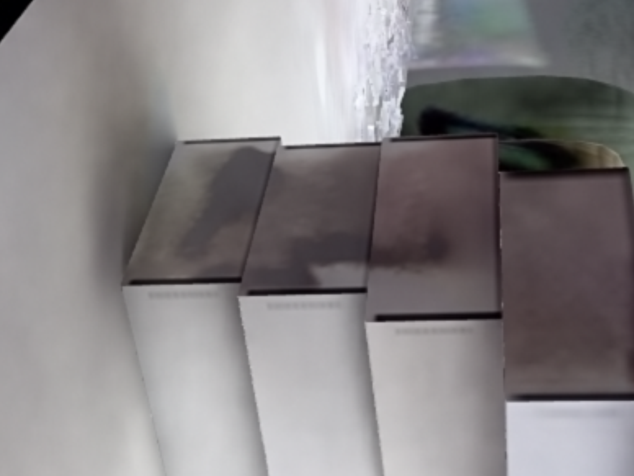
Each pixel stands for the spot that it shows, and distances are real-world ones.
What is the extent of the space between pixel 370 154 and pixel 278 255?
3.34 inches

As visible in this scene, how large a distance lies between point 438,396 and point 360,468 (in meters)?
0.061

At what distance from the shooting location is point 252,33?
2.569 ft

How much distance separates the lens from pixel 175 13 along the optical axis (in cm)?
59.6

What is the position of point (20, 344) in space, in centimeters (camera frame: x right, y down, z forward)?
(-9.3, 3.3, 39.0)

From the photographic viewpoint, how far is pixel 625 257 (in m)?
0.451

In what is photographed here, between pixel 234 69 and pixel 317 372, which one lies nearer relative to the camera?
pixel 317 372

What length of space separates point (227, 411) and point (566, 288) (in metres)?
0.160

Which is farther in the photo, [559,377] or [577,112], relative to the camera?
[577,112]

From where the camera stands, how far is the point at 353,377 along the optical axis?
492 mm

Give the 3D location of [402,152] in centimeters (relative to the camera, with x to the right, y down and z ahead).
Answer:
(3.7, -3.6, 53.6)

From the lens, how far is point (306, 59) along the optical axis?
1.003 metres

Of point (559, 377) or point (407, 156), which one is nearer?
point (559, 377)

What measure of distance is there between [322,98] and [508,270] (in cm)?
65.4

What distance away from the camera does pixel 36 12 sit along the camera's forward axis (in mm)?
414

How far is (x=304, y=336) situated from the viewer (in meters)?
0.483

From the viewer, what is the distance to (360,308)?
47.3 centimetres
